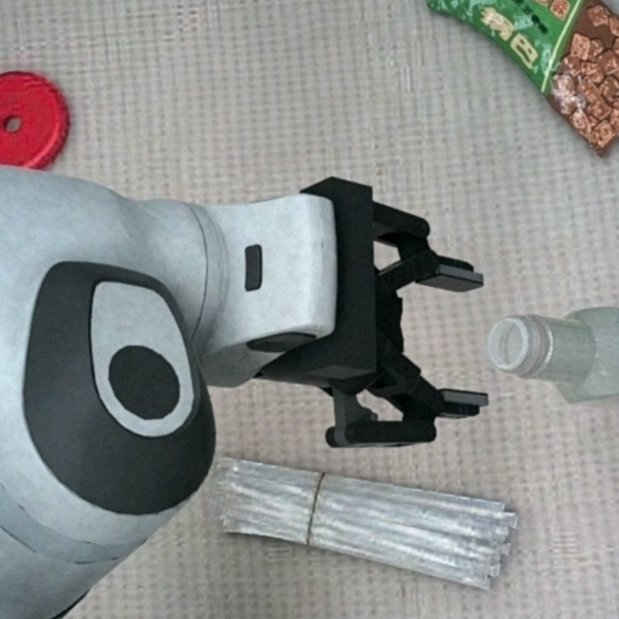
- Camera distance of the spot at column 48, row 67?
Options: 1.068m | 1.503m
- 1.068m
- What's the distance to the spot at column 126, row 101 from the camera position?
Options: 0.649m | 1.049m | 1.697m | 0.401m
- 1.049m
- Identify whichever of the spot at column 289, row 162 and the spot at column 14, row 222 lies farther from the camera.
Options: the spot at column 14, row 222 | the spot at column 289, row 162
- the spot at column 289, row 162
- closest to cam between the spot at column 71, row 121 and the spot at column 86, row 224?
Options: the spot at column 86, row 224 | the spot at column 71, row 121
- the spot at column 86, row 224
- Does the spot at column 549, row 51 sit beyond the 0.42m mark from the camera?
Options: No | Yes
- Yes
